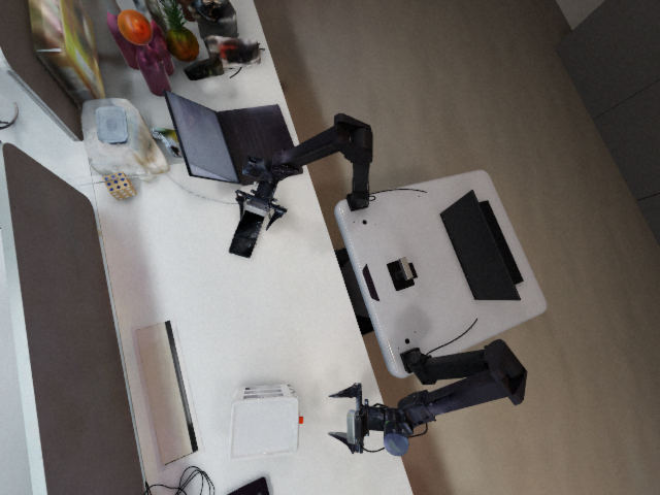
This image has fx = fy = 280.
| direct distance the pineapple near (186, 52)–the point at (369, 94) | 1.561 metres |
| real distance the rectangular box near (75, 57) to the bottle near (159, 83) | 0.216 metres |
| sensor-to-bottle near (159, 83) distance | 0.971 metres |
